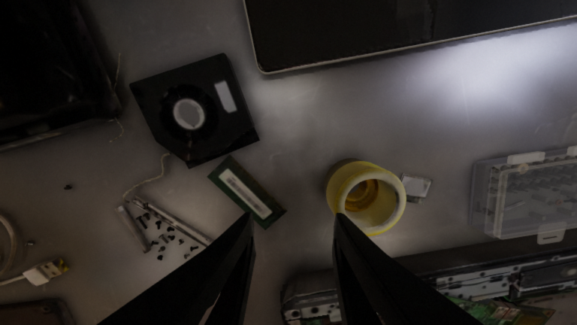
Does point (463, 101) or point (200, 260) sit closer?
point (200, 260)

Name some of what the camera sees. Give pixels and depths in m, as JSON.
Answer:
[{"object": "black cooling fan", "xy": [192, 130], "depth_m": 0.133}, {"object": "clear plastic parts box", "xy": [543, 180], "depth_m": 0.141}, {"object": "green ram stick", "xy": [228, 173], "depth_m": 0.152}, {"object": "small grey square", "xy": [412, 186], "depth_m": 0.161}, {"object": "yellow white tape roll", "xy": [336, 198], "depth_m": 0.120}, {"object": "white usb cable", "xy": [58, 265], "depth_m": 0.160}]

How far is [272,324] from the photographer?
7.52 inches

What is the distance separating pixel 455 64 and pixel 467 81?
0.018 metres

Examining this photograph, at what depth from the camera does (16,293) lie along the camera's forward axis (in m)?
0.170

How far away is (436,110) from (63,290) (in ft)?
1.198

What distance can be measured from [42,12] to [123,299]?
0.735 feet

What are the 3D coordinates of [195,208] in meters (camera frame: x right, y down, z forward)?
(-0.080, 0.039, 0.160)

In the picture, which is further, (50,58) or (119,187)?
(119,187)

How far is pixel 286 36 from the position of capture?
4.76 inches

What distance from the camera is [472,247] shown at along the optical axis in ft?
0.573

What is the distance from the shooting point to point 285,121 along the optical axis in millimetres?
147

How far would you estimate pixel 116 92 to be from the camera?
13.7cm

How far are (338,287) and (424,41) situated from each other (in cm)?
16.0

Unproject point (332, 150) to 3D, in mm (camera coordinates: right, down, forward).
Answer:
(36, -10, 154)

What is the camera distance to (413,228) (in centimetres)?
17.4

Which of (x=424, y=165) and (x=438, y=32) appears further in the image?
(x=424, y=165)

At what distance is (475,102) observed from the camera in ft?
0.495
